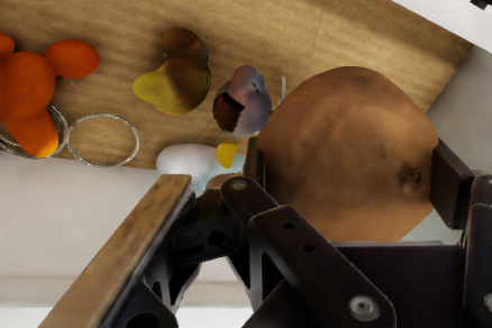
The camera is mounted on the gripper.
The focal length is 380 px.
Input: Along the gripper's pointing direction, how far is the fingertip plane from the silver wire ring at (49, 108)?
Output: 3.2 cm
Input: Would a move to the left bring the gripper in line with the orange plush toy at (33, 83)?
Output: Yes
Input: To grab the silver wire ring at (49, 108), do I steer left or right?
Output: Left
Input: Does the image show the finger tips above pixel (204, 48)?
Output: No
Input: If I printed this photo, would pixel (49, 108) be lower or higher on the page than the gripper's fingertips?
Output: Higher
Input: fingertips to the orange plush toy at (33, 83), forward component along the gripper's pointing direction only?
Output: 1.0 cm
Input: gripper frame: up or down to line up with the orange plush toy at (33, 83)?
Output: Up
